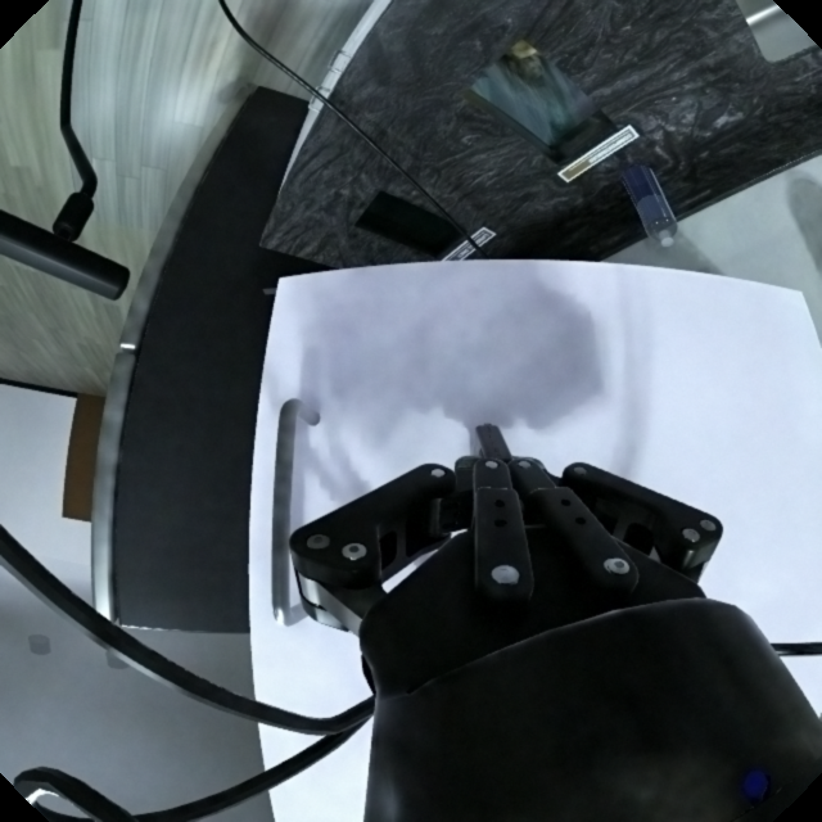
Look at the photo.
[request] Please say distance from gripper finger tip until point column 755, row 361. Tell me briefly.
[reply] About 18.8 centimeters from point column 755, row 361.
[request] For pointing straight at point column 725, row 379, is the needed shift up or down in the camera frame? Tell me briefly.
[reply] Go up to aim at point column 725, row 379.
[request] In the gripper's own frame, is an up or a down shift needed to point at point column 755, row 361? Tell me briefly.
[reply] The gripper should go up.
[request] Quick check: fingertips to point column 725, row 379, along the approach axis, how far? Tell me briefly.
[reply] 1.1 centimeters ahead.
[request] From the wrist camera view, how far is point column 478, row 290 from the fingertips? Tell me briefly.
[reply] 8.6 centimeters from the fingertips.
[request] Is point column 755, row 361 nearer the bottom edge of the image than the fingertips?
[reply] No.
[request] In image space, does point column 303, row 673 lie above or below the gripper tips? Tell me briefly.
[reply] Point column 303, row 673 appears below the gripper tips in the photo.
